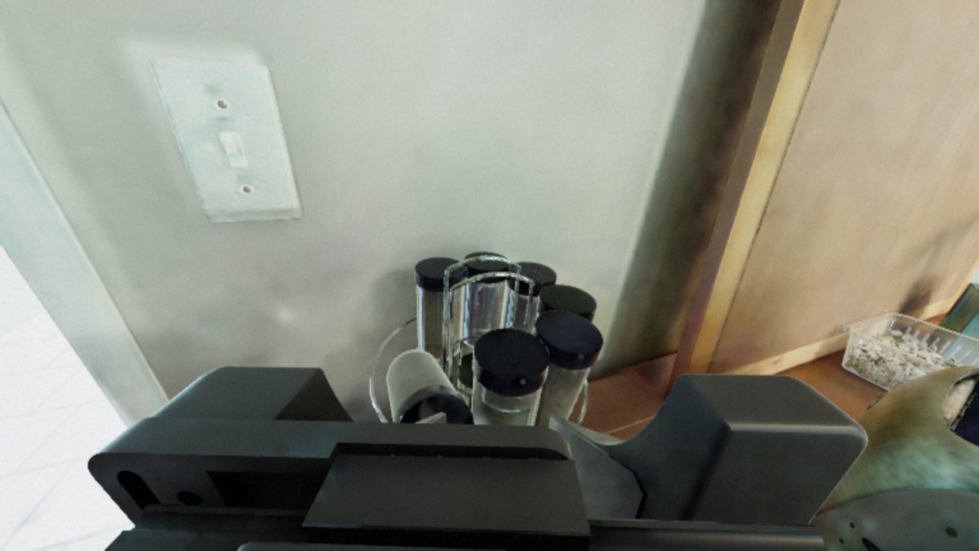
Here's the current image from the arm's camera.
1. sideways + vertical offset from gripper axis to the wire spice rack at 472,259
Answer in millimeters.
20 mm to the left, 46 mm up
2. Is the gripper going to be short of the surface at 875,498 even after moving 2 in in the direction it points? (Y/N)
N
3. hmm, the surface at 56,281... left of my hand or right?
Left
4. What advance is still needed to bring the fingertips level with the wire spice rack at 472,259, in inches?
4.0 in
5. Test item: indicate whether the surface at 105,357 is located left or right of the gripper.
Left
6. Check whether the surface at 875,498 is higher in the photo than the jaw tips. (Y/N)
N
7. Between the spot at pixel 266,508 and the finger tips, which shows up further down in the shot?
The spot at pixel 266,508
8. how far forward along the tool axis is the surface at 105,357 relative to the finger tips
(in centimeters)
9.1 cm
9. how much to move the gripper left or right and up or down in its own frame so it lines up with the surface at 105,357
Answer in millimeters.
339 mm to the left, 45 mm down
